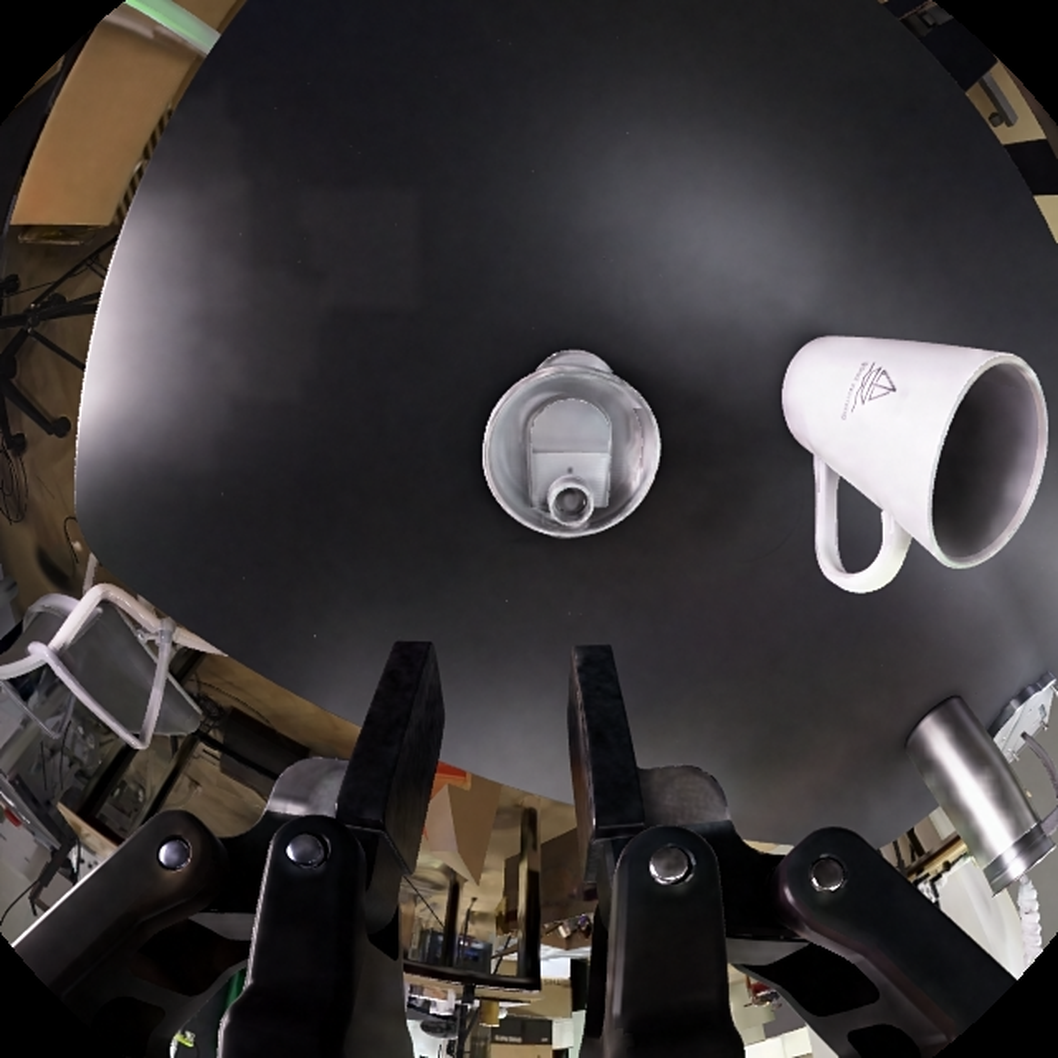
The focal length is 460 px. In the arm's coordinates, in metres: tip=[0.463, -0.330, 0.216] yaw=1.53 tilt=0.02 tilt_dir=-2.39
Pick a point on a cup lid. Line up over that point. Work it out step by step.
Cup lid: pixel (597, 450)
Going straight down, the gripper lands at: (524, 446)
Offset right in the picture ≈ 0.037 m
Offset up in the picture ≈ 0.001 m
Picture right, in the arm's axes = (cos(yaw), sin(yaw)) = (cos(1.53), sin(1.53)) = (0.041, 0.999)
Picture up, in the arm's axes = (-sin(yaw), cos(yaw)) = (-0.999, 0.041)
Move = offset right × picture right + offset up × picture up = 0.037 × (0.041, 0.999) + 0.001 × (-0.999, 0.041) = (0.001, 0.037) m
Goal = tip + move = (0.463, -0.330) + (0.001, 0.037) = (0.464, -0.293) m
Length of the move = √(0.001² + 0.037²) = 0.037 m
Lined up before the move (within 0.02 m)? 0.037 ≥ 0.02, so no
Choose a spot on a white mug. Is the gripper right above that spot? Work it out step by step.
White mug: pixel (982, 445)
Going straight down, the gripper lands at: (524, 446)
Offset right in the picture ≈ 0.211 m
Offset up in the picture ≈ 0.041 m
Picture right, in the arm's axes = (cos(yaw), sin(yaw)) = (cos(1.53), sin(1.53)) = (0.041, 0.999)
Picture up, in the arm's axes = (-sin(yaw), cos(yaw)) = (-0.999, 0.041)
Move = offset right × picture right + offset up × picture up = 0.211 × (0.041, 0.999) + 0.041 × (-0.999, 0.041) = (-0.032, 0.212) m
Goal = tip + move = (0.463, -0.330) + (-0.032, 0.212) = (0.431, -0.118) m
Length of the move = √((-0.032)² + 0.212²) = 0.214 m
Lined up (within 0.02 m)? 0.214 ≥ 0.02, so no
